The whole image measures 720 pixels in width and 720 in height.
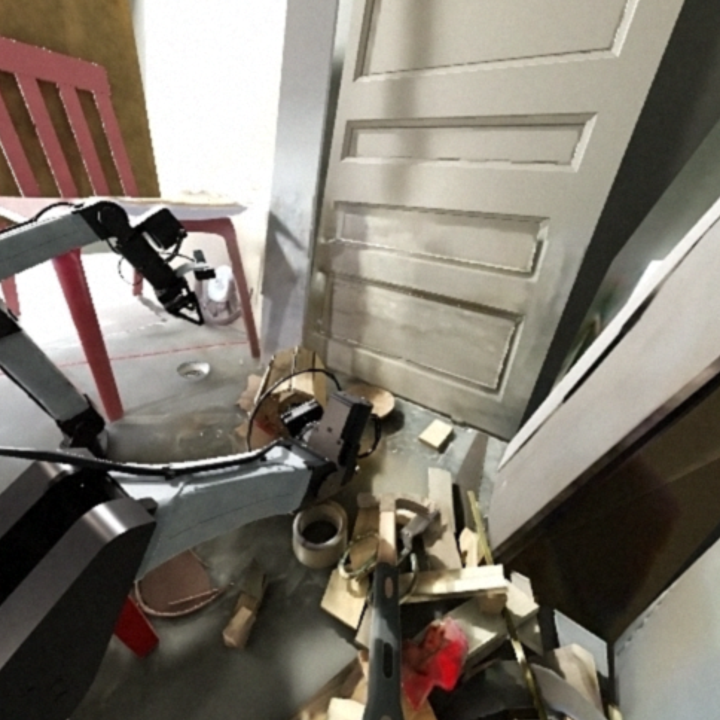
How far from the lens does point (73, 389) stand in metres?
0.63

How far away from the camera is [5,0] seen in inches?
34.79

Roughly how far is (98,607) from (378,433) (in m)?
0.33

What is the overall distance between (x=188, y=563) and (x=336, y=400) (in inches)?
16.93

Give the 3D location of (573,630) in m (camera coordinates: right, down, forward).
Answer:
(0.339, 0.428, 0.500)

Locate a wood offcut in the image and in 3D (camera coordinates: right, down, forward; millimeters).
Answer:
[305,719], at (-69, 451, 400)

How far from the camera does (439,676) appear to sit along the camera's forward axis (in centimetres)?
39.5

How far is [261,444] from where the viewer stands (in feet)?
2.31

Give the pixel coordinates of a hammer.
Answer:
(383, 667)

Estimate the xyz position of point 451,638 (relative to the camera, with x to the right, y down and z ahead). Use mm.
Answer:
(124, 378, 429)

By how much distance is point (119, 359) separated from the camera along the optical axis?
1.11 metres

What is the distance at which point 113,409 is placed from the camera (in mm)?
833

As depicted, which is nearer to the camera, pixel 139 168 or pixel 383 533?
pixel 383 533

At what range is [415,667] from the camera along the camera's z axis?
403mm

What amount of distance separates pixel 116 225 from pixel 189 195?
39.0cm

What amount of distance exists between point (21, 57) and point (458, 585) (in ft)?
5.85

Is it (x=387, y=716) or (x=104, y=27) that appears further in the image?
(x=104, y=27)

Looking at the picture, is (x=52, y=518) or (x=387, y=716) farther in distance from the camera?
(x=387, y=716)

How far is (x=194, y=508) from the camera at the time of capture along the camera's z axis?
0.720ft
